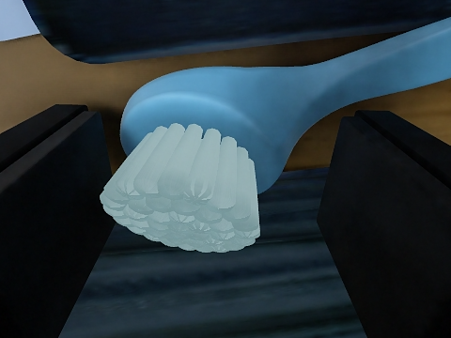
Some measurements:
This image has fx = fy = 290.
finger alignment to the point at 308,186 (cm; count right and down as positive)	(2.8, 1.6)
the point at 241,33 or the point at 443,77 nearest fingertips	point at 241,33
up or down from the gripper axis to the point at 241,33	up
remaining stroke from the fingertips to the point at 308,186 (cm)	2.0
